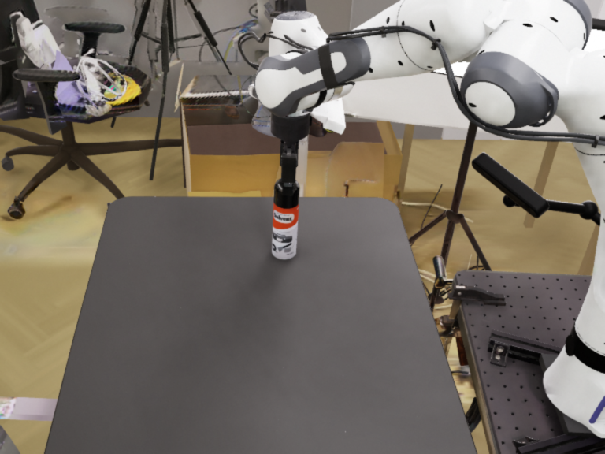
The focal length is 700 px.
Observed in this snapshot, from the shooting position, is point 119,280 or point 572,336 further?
point 119,280

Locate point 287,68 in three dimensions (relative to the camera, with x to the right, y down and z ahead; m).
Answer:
(-0.023, -0.248, 1.092)

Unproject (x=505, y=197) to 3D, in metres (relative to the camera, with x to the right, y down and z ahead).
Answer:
(0.398, -0.058, 1.371)

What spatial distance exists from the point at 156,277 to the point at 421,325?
0.54 m

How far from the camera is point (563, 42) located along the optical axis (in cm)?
86.4

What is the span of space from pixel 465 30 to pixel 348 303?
663 mm

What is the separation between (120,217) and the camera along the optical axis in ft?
5.23

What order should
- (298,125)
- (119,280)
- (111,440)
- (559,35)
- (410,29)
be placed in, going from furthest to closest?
(119,280) → (298,125) → (111,440) → (410,29) → (559,35)

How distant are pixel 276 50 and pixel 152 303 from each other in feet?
1.78

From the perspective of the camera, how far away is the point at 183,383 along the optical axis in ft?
3.98

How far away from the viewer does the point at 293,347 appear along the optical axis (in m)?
1.30

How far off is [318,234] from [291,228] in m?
0.14

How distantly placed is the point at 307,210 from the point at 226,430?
65.4 centimetres

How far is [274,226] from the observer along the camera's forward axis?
1464 millimetres

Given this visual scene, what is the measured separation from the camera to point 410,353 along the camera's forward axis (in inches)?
51.21

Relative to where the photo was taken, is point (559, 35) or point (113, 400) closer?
point (559, 35)

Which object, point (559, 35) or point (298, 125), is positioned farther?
point (298, 125)

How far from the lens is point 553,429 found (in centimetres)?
117.3

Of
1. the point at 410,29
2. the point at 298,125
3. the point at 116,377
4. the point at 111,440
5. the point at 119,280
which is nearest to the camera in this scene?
the point at 410,29

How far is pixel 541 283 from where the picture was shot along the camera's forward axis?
4.834 ft

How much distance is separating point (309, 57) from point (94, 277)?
2.214 ft

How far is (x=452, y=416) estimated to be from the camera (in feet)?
3.90

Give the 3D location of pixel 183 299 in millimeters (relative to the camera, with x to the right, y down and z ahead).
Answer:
(-237, 144, 1385)
